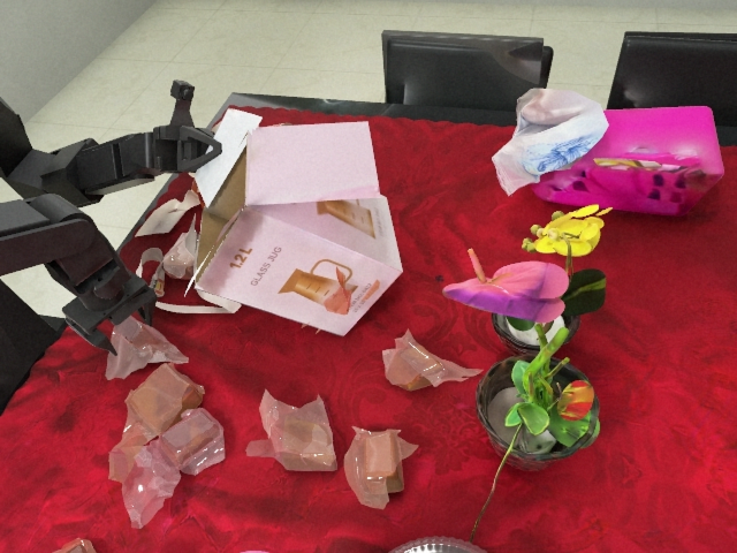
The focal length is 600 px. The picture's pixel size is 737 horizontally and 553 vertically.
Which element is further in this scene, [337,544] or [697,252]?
[697,252]

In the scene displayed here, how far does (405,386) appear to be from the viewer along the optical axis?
0.851 meters

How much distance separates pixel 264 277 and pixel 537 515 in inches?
18.06

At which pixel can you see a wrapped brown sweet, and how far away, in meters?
(143,497), 0.754 meters

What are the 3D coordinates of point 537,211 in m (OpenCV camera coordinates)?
(0.303, -0.117, 1.081)

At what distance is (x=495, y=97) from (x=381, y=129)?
0.892 ft

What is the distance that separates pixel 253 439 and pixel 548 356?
1.388 feet

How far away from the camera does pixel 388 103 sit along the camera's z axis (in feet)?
4.644

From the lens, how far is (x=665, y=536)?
700mm

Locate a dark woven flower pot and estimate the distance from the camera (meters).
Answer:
(537,417), 0.686 meters

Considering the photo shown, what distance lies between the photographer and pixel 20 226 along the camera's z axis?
0.659 m

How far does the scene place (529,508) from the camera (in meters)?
0.733

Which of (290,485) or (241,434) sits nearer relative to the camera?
(290,485)

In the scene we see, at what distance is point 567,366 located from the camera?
2.466 feet

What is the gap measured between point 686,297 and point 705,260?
91 millimetres

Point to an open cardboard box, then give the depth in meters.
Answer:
(333,204), 0.845 meters

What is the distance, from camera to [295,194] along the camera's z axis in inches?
29.08

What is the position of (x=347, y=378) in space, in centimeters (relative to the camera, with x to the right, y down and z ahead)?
(-3.1, 14.9, 88.1)

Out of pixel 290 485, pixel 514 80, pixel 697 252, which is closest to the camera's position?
pixel 290 485

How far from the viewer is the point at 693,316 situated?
2.954ft
